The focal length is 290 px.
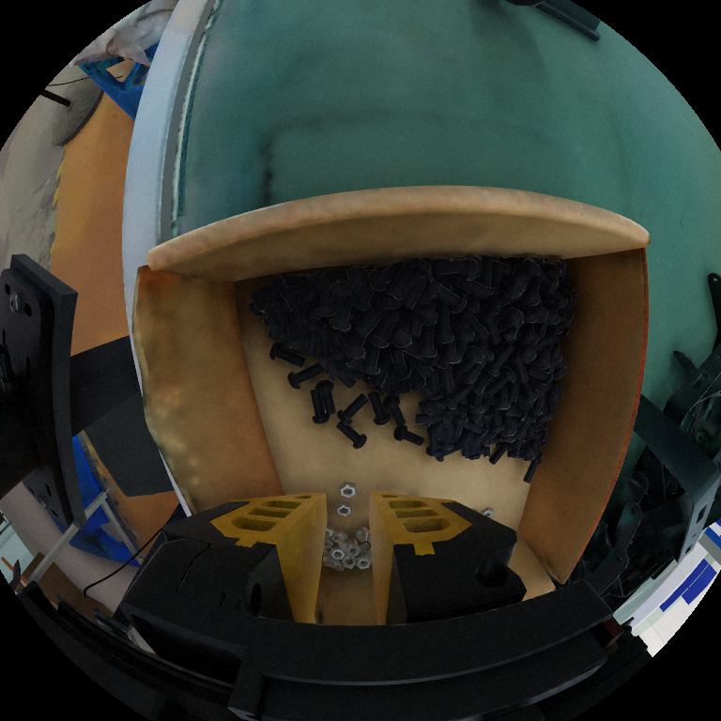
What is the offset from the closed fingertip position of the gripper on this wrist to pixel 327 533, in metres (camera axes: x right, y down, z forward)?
(-0.011, 0.025, 0.016)

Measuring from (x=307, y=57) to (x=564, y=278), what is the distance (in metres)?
0.136

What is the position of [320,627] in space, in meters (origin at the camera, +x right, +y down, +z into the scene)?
(-0.005, 0.033, 0.024)

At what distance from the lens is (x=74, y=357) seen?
0.157 m

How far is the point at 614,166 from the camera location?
84 mm

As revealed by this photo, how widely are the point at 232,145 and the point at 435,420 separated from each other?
0.433 feet

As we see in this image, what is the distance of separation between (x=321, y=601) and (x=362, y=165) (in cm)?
19.6

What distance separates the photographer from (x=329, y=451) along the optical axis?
11.0 centimetres

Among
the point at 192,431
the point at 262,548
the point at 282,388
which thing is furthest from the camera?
the point at 282,388

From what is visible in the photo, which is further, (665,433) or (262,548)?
(665,433)

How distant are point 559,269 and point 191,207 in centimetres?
13.5

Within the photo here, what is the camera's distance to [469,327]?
0.282 ft

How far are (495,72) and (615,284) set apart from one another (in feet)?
0.358

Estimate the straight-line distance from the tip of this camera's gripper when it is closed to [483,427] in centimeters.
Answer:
6.2

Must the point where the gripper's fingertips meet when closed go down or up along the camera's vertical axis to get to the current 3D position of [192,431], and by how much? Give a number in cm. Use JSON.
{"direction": "up", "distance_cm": 3.8}

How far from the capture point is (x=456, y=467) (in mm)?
116

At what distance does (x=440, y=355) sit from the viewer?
88 millimetres

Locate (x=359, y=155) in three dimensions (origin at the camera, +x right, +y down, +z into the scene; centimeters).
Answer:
(-0.1, -7.4, 8.6)

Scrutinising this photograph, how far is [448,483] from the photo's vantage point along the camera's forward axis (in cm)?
11.8

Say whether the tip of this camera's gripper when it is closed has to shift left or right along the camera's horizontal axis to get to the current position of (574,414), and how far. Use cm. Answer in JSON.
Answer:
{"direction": "right", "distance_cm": 9.1}

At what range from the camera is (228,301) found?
88 millimetres

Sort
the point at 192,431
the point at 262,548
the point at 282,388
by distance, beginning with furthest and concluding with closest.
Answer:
the point at 282,388
the point at 192,431
the point at 262,548

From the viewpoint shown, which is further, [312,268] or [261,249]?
[312,268]

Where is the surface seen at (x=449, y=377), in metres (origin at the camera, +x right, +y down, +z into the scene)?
(0.030, 0.006, 0.095)

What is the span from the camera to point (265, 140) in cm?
8.2

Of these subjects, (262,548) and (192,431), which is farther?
(192,431)

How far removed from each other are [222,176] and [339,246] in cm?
6.8
